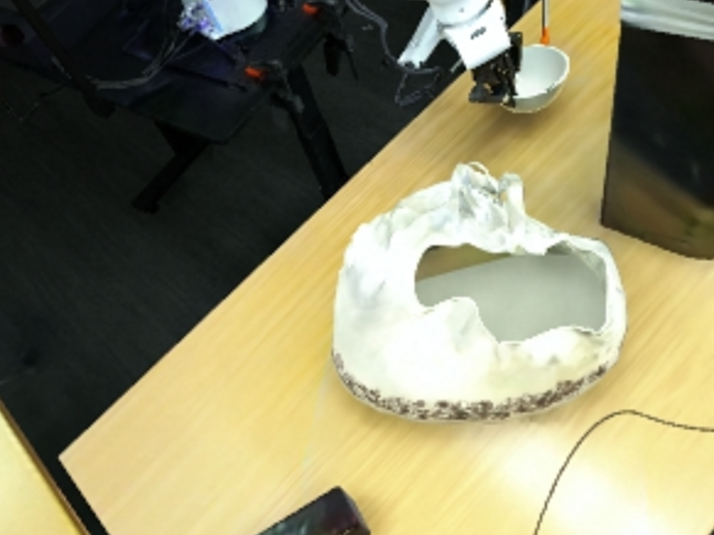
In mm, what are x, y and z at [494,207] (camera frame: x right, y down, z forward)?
(177, -76, 812)

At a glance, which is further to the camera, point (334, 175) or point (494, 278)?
point (334, 175)

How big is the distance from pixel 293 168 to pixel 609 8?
128.4 cm

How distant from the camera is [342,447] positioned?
0.855m

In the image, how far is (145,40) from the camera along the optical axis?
5.197 feet

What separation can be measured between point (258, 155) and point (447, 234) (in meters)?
1.729

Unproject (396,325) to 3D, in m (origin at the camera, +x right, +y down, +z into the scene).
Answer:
(0.046, 0.070, 0.728)

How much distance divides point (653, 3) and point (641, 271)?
15.30 inches

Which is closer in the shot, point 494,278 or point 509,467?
point 509,467

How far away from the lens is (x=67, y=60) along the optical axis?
144.2cm

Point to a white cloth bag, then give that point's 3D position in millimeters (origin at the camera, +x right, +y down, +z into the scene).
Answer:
[494, 317], at (202, 76, 911)

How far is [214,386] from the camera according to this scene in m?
0.966

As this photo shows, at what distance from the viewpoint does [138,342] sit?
200.8 centimetres

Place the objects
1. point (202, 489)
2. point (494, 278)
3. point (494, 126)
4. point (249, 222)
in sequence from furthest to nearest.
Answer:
point (249, 222)
point (494, 126)
point (494, 278)
point (202, 489)

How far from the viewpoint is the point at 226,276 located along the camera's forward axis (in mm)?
2073

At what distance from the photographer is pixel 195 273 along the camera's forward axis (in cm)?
211.6

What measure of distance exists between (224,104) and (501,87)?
64.5 cm

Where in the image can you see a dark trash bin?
(690,101)

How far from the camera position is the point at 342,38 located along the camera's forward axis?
1468mm
